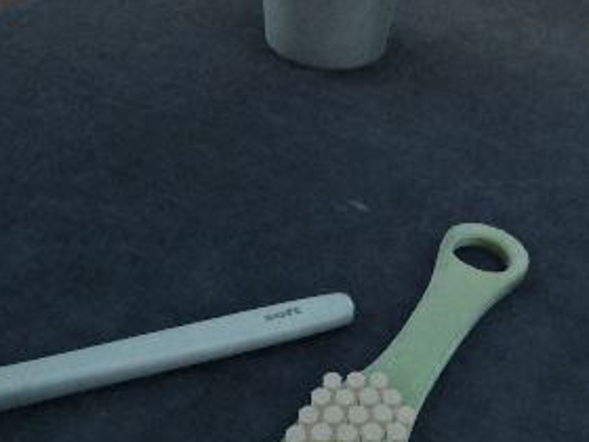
(1) What's the depth of the toothbrush at (15,390) in this frame? Answer in cm.
Solution: ~16.9 cm
(2) Work out which of the spot at pixel (320,41) and the spot at pixel (438,367) is closer to the camera.
Solution: the spot at pixel (438,367)
(3) Camera-to-spot at pixel (432,304) range? Answer in cm.
Solution: ~19.5 cm
(4) Which of the spot at pixel (62,375) or the spot at pixel (367,28) is the shorter distance from the camera?
Solution: the spot at pixel (62,375)
(5) Tell me the distance from the camera to the spot at pixel (394,407). Answer in cm.
Solution: ~15.3 cm
